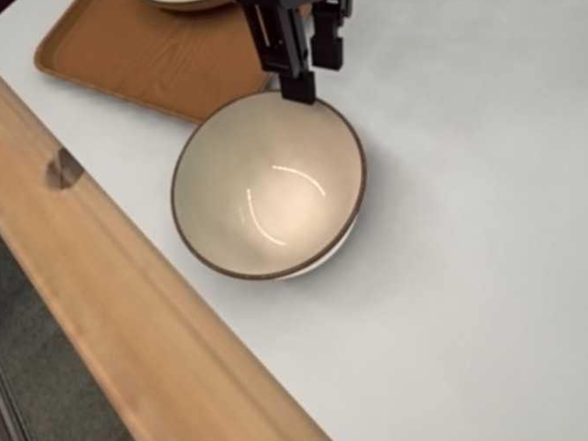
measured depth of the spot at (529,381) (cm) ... 20.7
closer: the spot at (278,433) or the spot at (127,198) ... spot at (278,433)
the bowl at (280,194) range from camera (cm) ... 27.4
